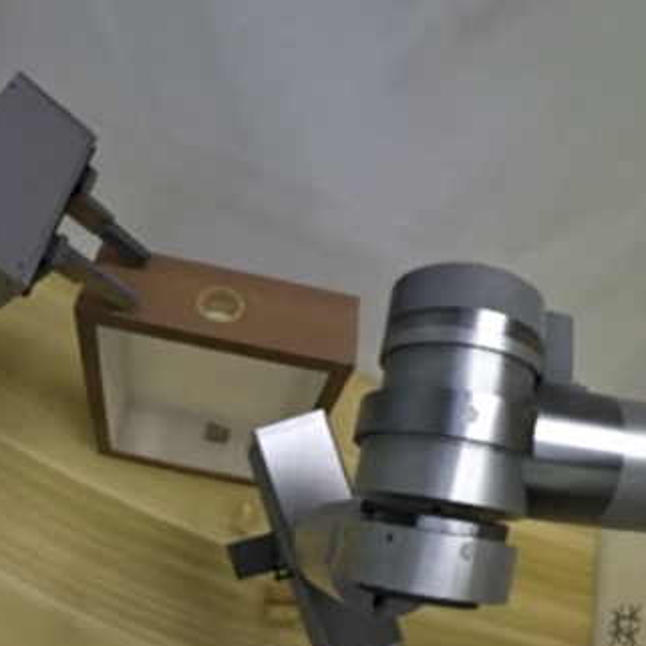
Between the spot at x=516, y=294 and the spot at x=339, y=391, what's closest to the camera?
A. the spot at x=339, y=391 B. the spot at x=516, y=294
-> B
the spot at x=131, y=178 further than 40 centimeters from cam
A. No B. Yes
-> B
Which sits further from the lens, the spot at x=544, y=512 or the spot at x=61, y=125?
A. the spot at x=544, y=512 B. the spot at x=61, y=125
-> B
